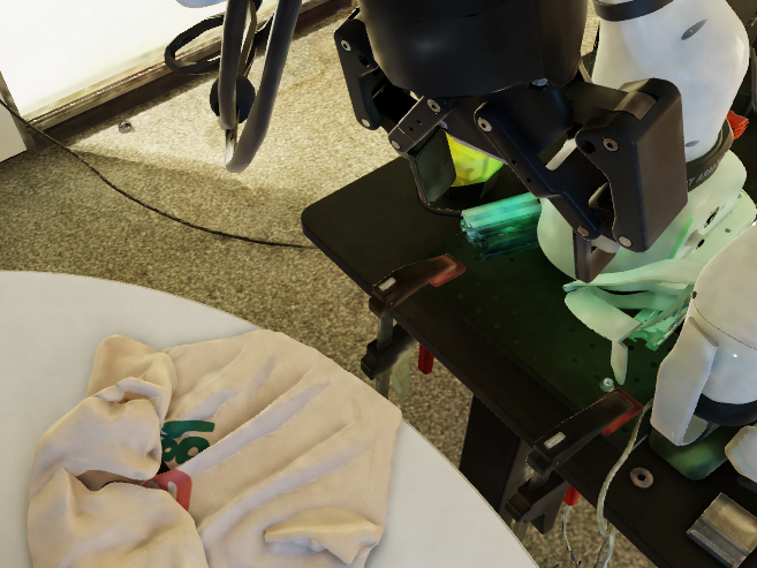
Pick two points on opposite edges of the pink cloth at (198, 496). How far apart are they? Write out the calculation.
Actual size ~ 32.4 cm
Edges: (28, 496), (388, 496)
Size in pixels = 388 - 28 = 360 px
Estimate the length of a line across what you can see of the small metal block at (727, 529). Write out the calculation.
Actual size ~ 4.6 cm
Edges: (709, 553), (744, 509)
Size in pixels = sqrt((744 - 709)**2 + (553 - 509)**2) = 56 px
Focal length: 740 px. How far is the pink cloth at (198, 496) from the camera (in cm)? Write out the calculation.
Depth = focal length * actual size / size in pixels = 740 * 32.4 / 360 = 66.6 cm
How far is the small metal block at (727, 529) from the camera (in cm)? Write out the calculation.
Depth = focal length * actual size / size in pixels = 740 * 4.6 / 56 = 60.8 cm
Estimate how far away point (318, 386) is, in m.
0.74
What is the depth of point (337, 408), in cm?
72.4
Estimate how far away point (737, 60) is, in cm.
54.9
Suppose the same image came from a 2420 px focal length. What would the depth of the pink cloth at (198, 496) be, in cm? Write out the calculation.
Depth = focal length * actual size / size in pixels = 2420 * 32.4 / 360 = 217.8 cm
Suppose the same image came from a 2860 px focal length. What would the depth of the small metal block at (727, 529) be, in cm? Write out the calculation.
Depth = focal length * actual size / size in pixels = 2860 * 4.6 / 56 = 234.9 cm
